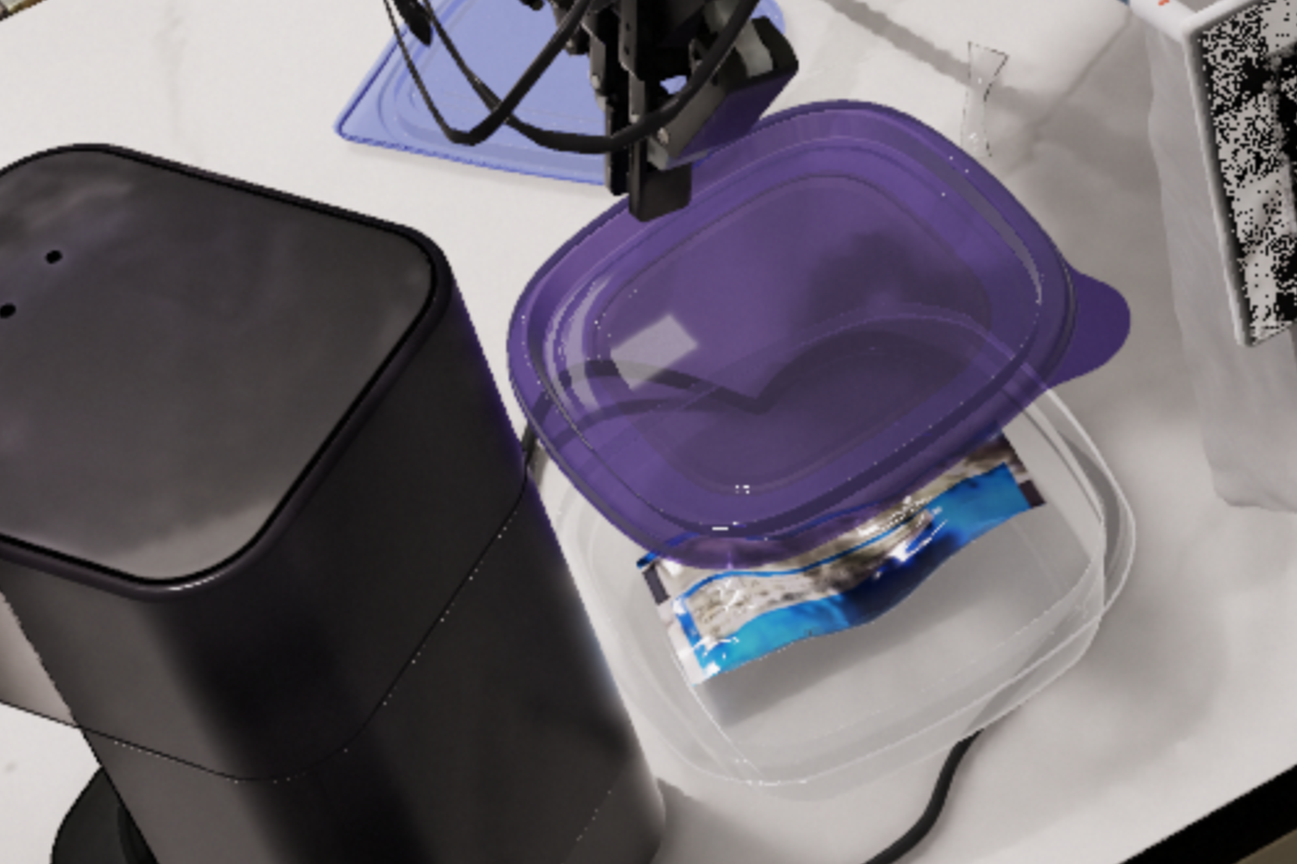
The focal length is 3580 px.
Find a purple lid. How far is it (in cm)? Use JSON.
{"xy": [935, 291], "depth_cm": 115.2}
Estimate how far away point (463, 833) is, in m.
1.03
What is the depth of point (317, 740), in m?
0.96
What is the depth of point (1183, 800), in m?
1.10
